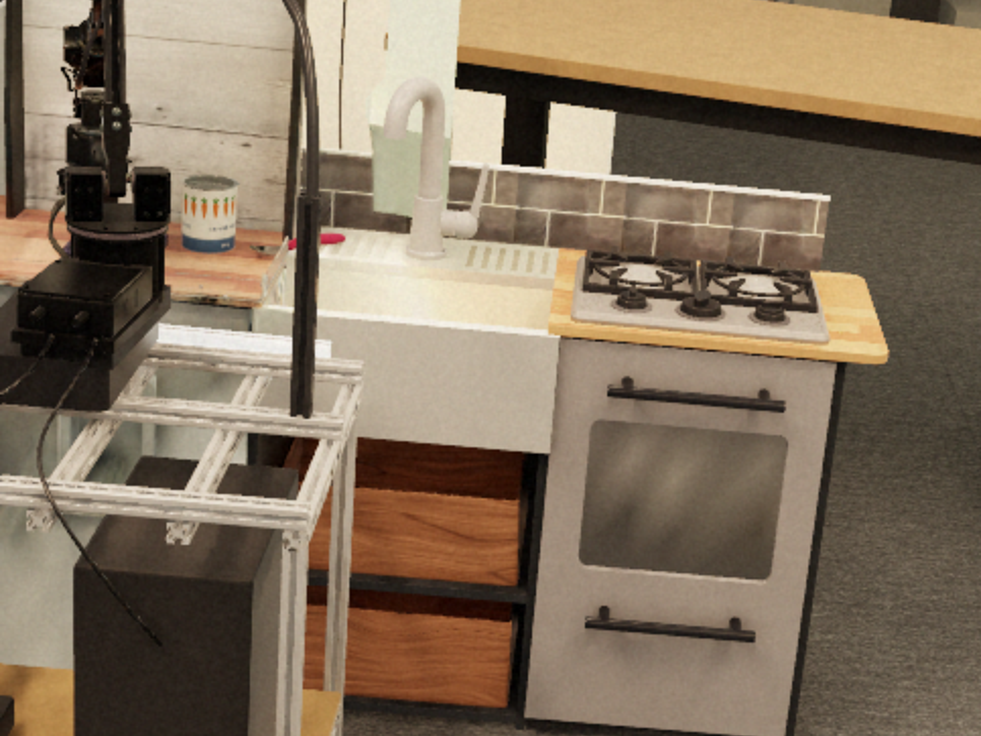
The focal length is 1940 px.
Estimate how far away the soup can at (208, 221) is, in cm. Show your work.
True size ~ 7.5 cm
Opposite edges: (207, 253), (210, 191)
Apparent size = sqrt((210 - 207)**2 + (253 - 191)**2) = 62 px
Depth = focal length * true size / apparent size = 1940 * 7.5 / 62 = 234.7 cm
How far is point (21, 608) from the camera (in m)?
2.28
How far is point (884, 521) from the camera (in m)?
3.00
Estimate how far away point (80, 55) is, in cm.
209.9
